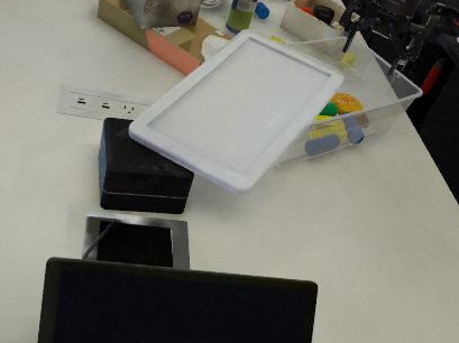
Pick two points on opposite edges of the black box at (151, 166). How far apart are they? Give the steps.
Physical span ≈ 12.4 cm
Opposite edges: (98, 163), (186, 168)
Apparent span = sqrt((186 - 98)^2 + (168 - 163)^2) = 88 px
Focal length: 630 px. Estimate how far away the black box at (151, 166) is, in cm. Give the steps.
Depth = focal length * physical span / apparent span = 630 * 12.4 / 88 = 88.8 cm
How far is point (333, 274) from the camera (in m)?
0.90
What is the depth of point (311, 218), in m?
0.98
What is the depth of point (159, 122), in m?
0.89
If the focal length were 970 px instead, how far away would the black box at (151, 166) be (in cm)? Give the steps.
Depth = focal length * physical span / apparent span = 970 * 12.4 / 88 = 136.7 cm
